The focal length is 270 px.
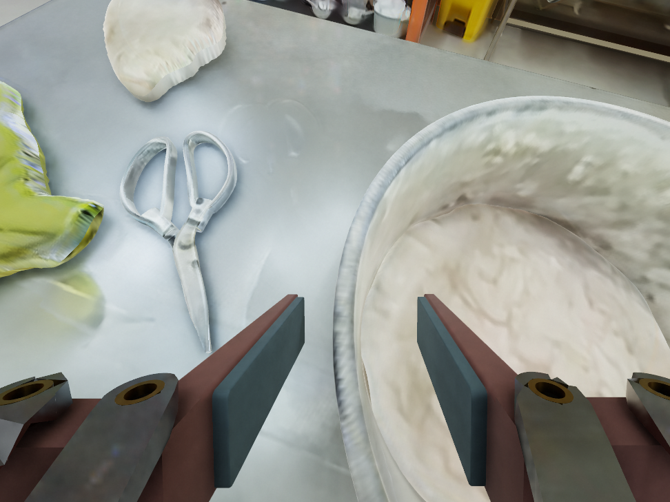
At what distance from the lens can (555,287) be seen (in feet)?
0.555

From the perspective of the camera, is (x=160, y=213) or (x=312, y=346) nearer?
(x=312, y=346)

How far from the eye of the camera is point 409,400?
0.155m

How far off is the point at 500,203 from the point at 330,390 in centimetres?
19.7

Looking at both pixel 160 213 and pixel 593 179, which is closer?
pixel 593 179

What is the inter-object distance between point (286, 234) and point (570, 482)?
0.759 ft

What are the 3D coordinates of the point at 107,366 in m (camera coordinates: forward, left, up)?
(0.216, 0.150, -0.075)

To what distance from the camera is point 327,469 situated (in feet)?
0.603

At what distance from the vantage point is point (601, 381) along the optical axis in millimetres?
148

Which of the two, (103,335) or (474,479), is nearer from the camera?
(474,479)

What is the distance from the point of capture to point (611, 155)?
5.45 inches

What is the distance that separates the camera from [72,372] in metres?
0.216

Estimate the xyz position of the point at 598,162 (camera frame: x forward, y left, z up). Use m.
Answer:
(0.145, -0.172, 0.058)

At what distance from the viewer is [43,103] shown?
1.049 feet

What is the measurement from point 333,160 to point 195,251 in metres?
0.151

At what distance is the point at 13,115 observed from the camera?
28.6cm

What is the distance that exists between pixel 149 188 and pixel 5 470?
0.889 feet
